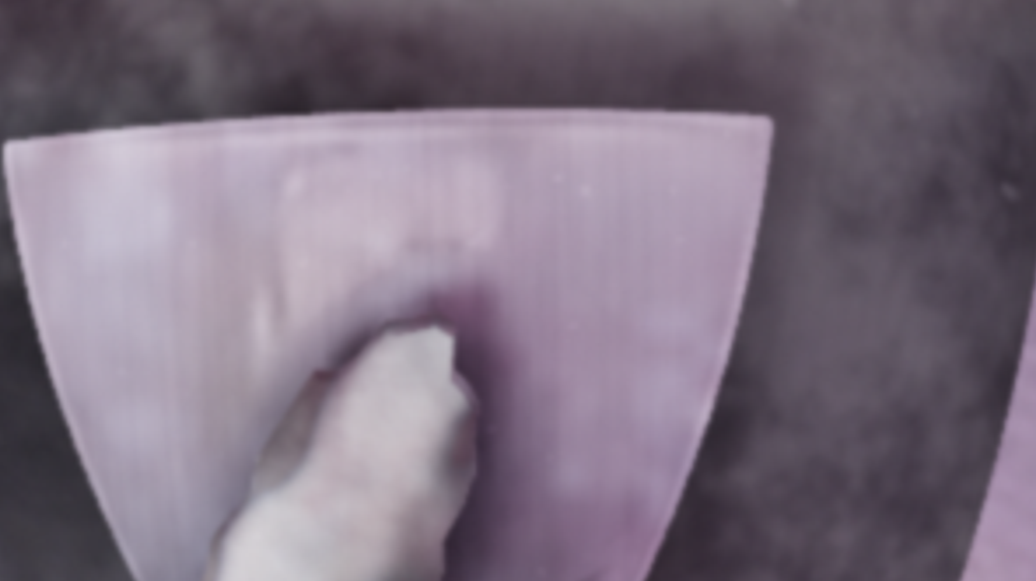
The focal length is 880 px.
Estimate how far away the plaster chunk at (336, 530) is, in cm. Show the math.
Actual size ≈ 2.3 cm
Endpoints: (248, 495), (443, 573)
Apparent size = √((443 − 248)² + (573 − 495)²) = 210 px
Depth = focal length × actual size / apparent size = 880 × 2.3 / 210 = 9.6 cm
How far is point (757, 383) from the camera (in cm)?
13.9
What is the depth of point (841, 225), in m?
0.135
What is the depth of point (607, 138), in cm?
9.6
